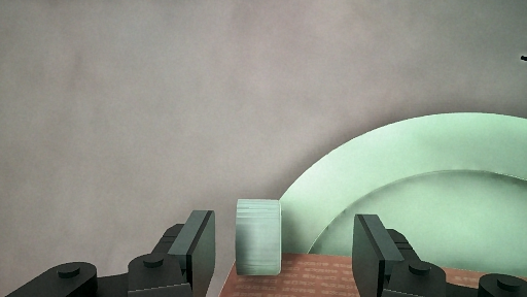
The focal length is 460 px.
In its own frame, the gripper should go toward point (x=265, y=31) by 0.8 cm left and 7.0 cm up.
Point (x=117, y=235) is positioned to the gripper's left.
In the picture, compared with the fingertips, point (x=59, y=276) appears lower.
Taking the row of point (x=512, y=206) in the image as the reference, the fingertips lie below it.
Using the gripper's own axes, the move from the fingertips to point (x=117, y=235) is 8.1 cm left, 2.7 cm down and 6.7 cm forward.
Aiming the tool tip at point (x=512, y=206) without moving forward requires 9.2 cm right and 0.1 cm up.
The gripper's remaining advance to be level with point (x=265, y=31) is 5.5 cm.
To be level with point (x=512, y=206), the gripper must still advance 3.7 cm.
